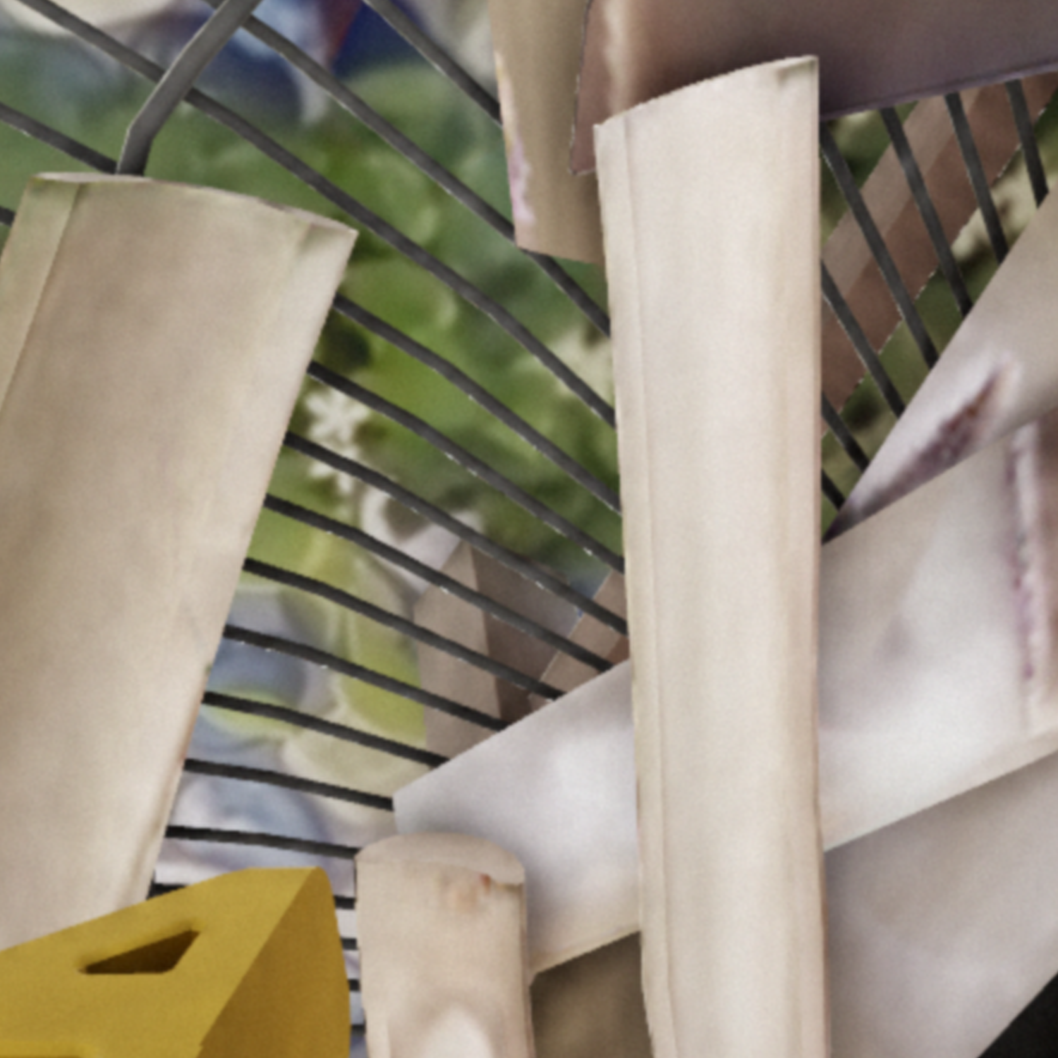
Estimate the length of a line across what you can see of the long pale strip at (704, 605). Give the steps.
Physical size ≈ 1.8 cm
Endpoints: (627, 606), (818, 604)
Size in the image = √((818 − 627)² + (606 − 604)²) = 191 px
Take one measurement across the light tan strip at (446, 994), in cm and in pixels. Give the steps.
Physical size ≈ 1.7 cm
Endpoints: (361, 1001), (528, 988)
Size in the image = √((528 − 361)² + (1001 − 988)²) = 168 px
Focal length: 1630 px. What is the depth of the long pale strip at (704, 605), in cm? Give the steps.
Depth = focal length × physical size ÷ size in the image = 1630 × 1.8 ÷ 191 = 15.4 cm
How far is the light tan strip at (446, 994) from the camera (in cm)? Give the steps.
Depth = focal length × physical size ÷ size in the image = 1630 × 1.7 ÷ 168 = 16.5 cm
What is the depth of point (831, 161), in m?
0.171
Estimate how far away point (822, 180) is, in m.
0.436
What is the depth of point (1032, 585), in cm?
16.8
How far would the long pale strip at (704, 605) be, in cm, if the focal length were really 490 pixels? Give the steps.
Depth = focal length × physical size ÷ size in the image = 490 × 1.8 ÷ 191 = 4.6 cm
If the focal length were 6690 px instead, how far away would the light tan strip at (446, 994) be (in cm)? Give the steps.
Depth = focal length × physical size ÷ size in the image = 6690 × 1.7 ÷ 168 = 67.7 cm
